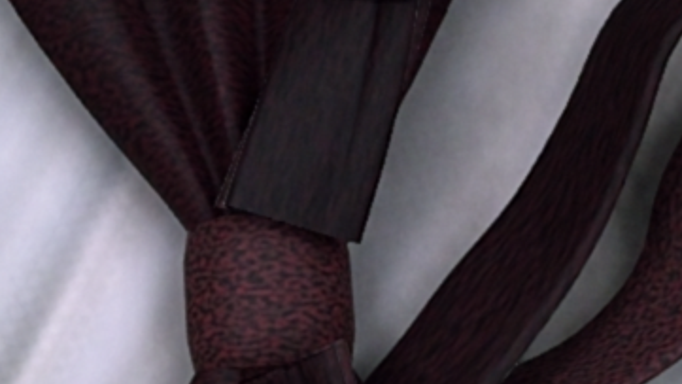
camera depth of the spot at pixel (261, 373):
4 inches
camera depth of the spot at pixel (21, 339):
5 inches
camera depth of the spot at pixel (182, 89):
5 inches
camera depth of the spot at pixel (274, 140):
4 inches
